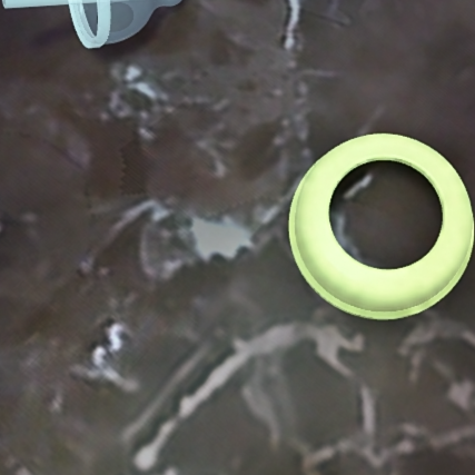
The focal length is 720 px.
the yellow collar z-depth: 9.1 inches.
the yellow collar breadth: 2.4 inches.
